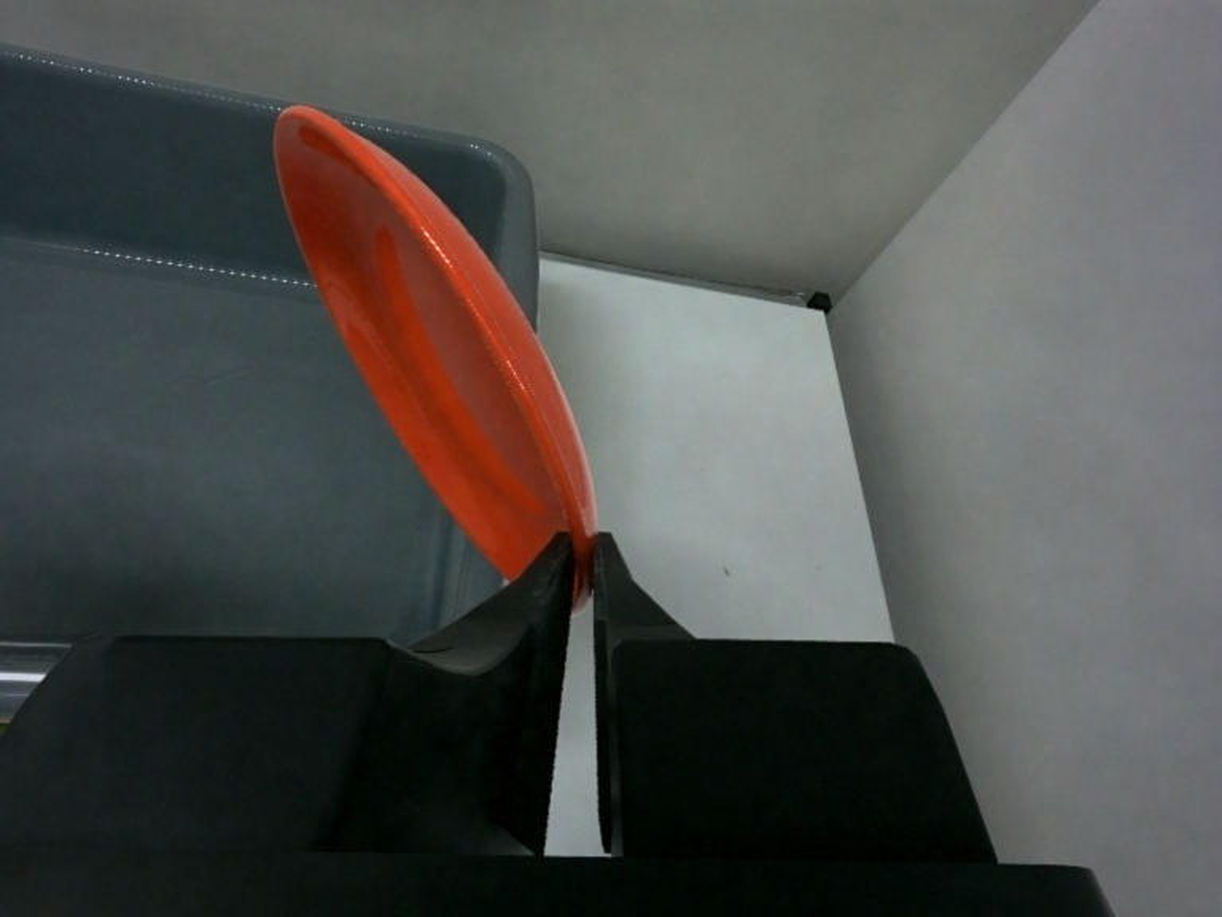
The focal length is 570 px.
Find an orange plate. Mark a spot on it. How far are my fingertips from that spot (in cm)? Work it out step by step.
Where the fingertips would meet: at (583, 523), depth ≈ 14.5 cm
Orange plate: at (505, 416), depth ≈ 16.3 cm
Ahead = object depth - fingertip depth = 16.3 - 14.5 = 1.8 cm
Right of the fingertips ≈ -2.3 cm
Down from the fingertips ≈ -2.8 cm
Straight-line distance = √(ahead² + right² + down²) = √(1.8² + (-2.3)² + (-2.8)²) = 4.0 cm
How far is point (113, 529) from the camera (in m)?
0.368
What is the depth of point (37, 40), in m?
0.428
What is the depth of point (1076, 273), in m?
0.392
